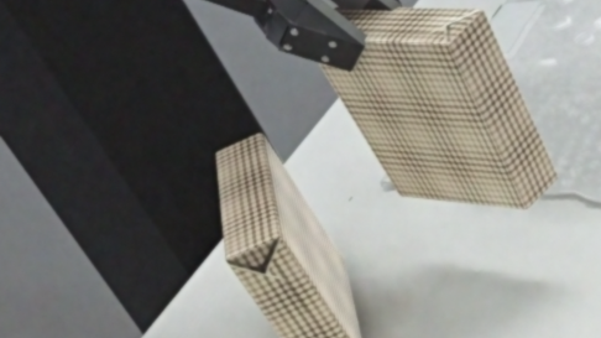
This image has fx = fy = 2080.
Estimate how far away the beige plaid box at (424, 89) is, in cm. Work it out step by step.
Real size: about 11.0 cm
Endpoints: (389, 11), (476, 204)
Size in pixels = sqrt((476 - 389)^2 + (204 - 11)^2) = 212 px
Depth = focal length * real size / size in pixels = 2080 * 11.0 / 212 = 107.9 cm
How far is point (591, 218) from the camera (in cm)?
112.0
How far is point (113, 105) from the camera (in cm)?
179.9
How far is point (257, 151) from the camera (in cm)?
111.2
